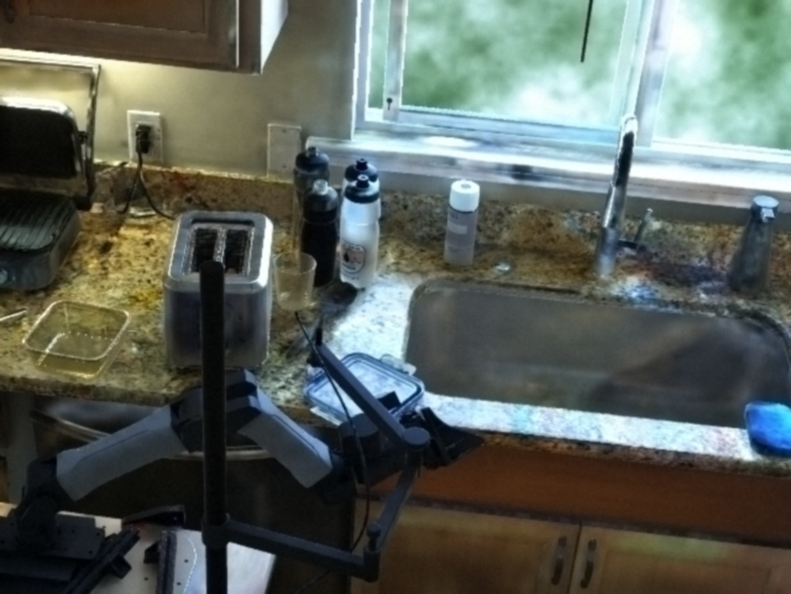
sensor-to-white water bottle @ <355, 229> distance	2.5 m.
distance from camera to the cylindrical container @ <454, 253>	2.7 m.
